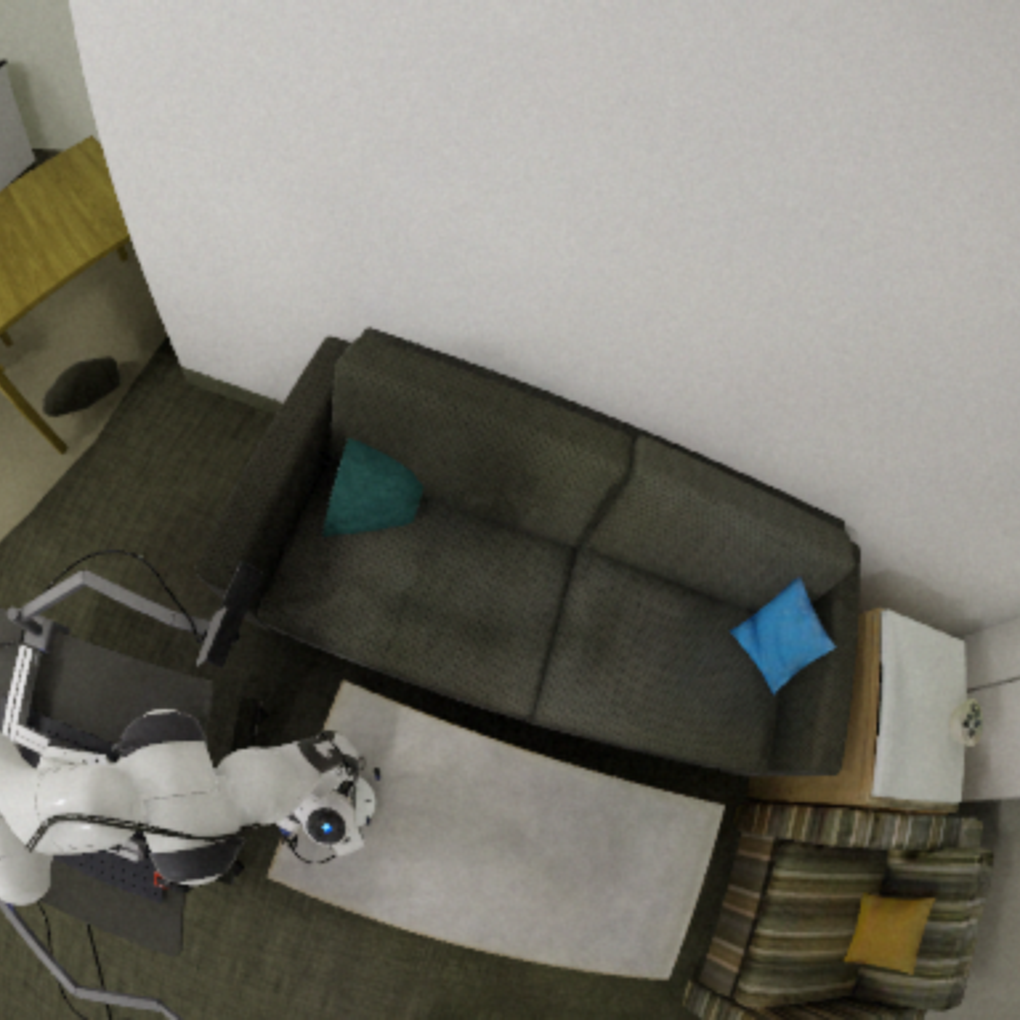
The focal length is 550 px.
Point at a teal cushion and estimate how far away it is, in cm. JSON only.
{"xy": [367, 476], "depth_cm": 140.1}
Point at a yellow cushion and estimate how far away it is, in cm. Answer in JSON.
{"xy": [891, 931], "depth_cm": 111.5}
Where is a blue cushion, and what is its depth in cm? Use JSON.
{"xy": [798, 636], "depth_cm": 143.5}
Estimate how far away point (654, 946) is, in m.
1.151
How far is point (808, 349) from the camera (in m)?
1.052
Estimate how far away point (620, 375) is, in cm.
132.3
